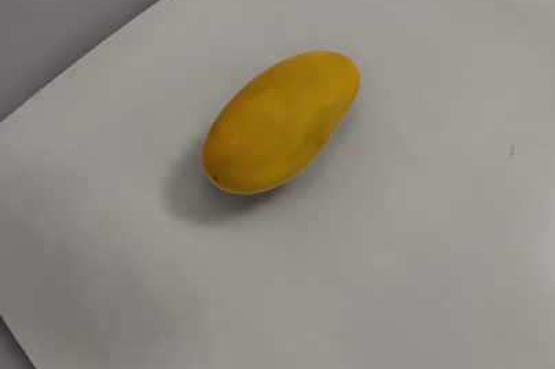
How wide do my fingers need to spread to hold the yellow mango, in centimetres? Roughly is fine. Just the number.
6
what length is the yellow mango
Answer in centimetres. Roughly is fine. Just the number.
11
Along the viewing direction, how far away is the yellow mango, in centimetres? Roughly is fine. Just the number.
27
